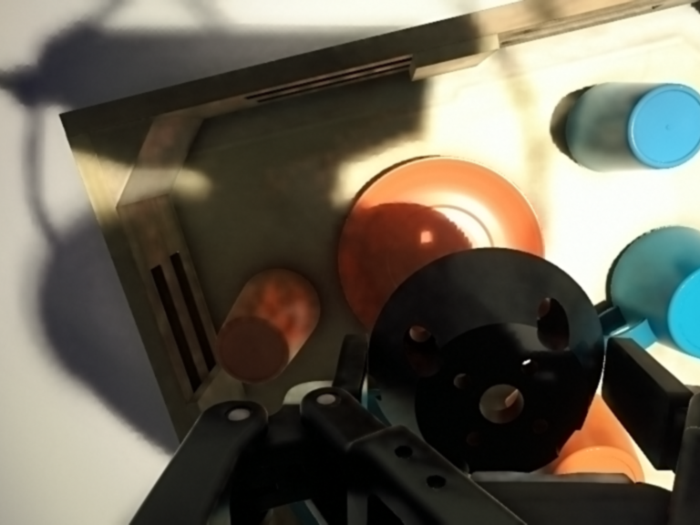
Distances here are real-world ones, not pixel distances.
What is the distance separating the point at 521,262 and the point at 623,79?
13.8 cm

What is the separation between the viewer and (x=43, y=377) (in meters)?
0.287

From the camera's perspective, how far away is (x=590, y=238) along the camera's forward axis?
243mm

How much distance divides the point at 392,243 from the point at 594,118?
10.5cm

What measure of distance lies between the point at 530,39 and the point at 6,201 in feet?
0.849

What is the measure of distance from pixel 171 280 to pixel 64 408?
11.5 cm

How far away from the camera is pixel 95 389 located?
28.6 cm

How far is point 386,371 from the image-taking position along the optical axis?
5.92 inches

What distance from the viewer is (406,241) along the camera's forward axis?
24.6 cm

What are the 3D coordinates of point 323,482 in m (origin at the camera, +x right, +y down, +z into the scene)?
(-0.006, 0.049, 0.114)

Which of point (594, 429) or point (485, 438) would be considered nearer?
point (485, 438)

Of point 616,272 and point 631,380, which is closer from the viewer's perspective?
point 631,380

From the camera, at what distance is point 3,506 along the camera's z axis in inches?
12.20

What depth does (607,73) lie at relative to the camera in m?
0.224

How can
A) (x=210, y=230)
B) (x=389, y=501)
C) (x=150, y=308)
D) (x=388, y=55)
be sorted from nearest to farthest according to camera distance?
1. (x=389, y=501)
2. (x=388, y=55)
3. (x=150, y=308)
4. (x=210, y=230)

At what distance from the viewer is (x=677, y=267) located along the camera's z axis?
0.680 ft

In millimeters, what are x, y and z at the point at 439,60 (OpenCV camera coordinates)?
(33, -73, 182)
